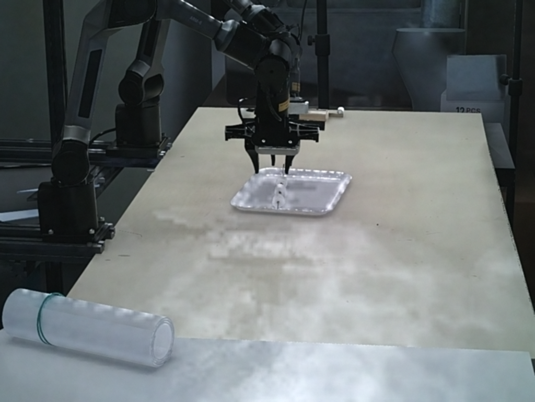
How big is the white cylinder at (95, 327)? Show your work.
True size ≈ 24.0 cm
Opposite edges: (3, 307), (172, 345)
Apparent size = sqrt((172 - 3)^2 + (345 - 307)^2) = 173 px
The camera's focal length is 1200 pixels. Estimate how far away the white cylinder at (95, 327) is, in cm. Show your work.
Distance from the camera = focal length * true size / apparent size = 1200 * 24.0 / 173 = 166.5 cm
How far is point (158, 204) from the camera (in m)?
2.246
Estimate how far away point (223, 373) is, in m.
1.538
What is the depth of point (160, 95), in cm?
392.6
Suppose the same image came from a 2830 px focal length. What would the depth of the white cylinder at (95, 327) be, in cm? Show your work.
Distance from the camera = focal length * true size / apparent size = 2830 * 24.0 / 173 = 392.6 cm
